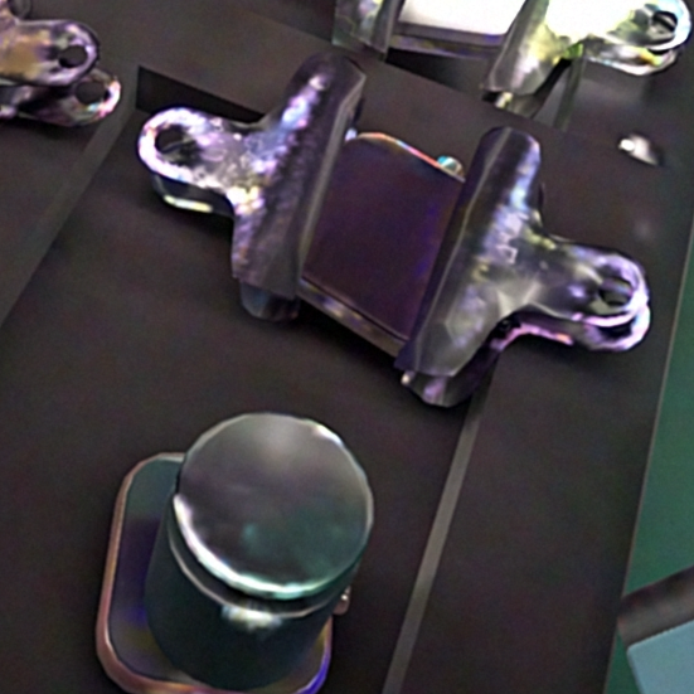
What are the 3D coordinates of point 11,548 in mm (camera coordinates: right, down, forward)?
(-59, 36, 224)

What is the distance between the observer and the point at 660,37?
290 mm

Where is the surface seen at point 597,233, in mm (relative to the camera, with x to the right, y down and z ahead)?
(54, -25, 279)

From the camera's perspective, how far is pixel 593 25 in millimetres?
293

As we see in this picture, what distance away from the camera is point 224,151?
0.844 feet

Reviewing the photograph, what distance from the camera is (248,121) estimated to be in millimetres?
280

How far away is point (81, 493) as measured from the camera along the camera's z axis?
233 mm

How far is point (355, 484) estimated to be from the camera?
0.618ft

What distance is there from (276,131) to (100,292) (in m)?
0.049

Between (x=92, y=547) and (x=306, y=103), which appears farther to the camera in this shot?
(x=306, y=103)

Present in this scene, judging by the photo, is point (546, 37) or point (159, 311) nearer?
point (159, 311)

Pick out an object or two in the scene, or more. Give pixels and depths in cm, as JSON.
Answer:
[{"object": "weight", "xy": [305, 525], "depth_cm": 18.2}]

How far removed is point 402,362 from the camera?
0.805ft

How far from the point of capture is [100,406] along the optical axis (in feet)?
0.799

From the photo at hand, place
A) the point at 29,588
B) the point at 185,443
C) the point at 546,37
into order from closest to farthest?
the point at 29,588
the point at 185,443
the point at 546,37

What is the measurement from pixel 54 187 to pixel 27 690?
9.9 centimetres

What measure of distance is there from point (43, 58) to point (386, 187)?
74 mm

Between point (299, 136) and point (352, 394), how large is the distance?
0.053 m
